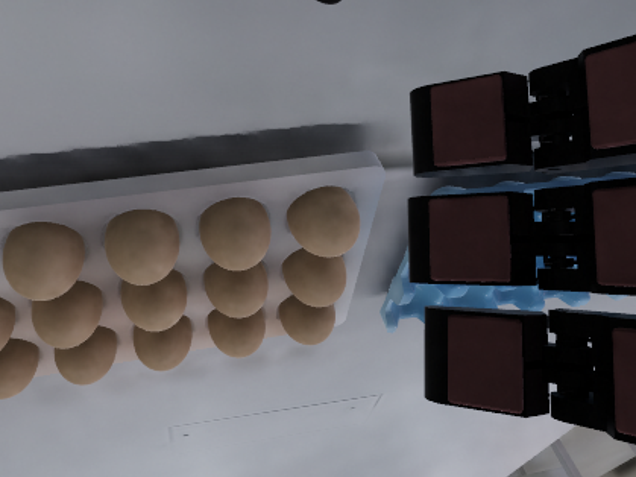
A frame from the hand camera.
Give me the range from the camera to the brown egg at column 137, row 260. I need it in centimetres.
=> 25.0 cm
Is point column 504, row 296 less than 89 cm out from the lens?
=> yes
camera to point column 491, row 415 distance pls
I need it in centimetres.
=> 80.4 cm
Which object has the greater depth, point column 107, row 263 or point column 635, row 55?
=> point column 107, row 263
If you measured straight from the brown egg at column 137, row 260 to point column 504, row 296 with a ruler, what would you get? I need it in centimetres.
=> 34.0 cm
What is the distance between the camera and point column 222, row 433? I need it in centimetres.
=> 59.4 cm
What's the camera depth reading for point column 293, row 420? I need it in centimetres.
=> 61.8 cm
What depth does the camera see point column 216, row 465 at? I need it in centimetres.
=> 67.2 cm
